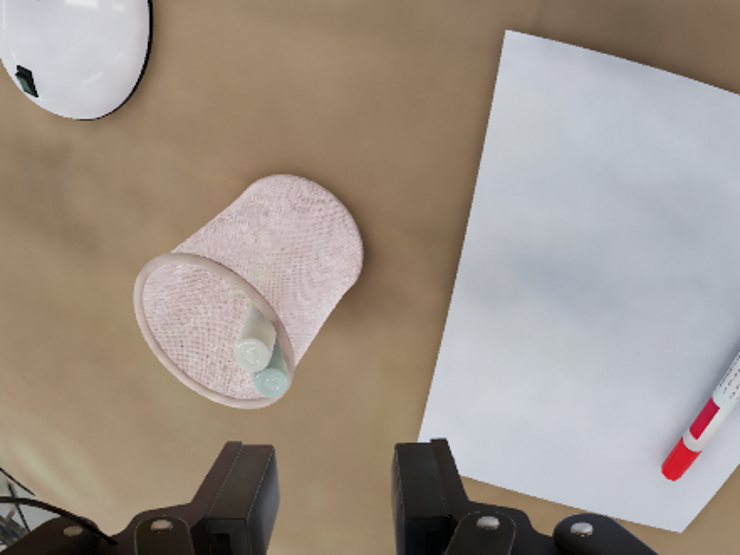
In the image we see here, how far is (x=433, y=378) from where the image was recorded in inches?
13.96

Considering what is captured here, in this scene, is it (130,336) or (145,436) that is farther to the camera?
(145,436)

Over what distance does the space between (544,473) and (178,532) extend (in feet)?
1.035

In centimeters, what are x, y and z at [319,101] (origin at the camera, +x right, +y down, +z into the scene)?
(-2.6, -8.9, 28.6)

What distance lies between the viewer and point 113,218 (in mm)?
386

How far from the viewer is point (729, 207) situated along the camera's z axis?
0.773 ft

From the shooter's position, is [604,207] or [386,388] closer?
[604,207]

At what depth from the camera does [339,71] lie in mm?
273

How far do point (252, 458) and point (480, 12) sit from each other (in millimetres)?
203

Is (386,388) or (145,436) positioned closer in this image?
(386,388)

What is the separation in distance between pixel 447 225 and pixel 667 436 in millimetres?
191

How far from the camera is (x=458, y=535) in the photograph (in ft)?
0.344

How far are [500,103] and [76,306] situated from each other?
1.291ft

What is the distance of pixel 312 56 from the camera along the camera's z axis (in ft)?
0.897

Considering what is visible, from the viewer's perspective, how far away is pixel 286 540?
551 millimetres

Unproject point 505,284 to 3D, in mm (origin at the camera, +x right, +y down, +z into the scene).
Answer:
(72, 4, 301)

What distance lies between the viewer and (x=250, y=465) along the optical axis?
15.0cm
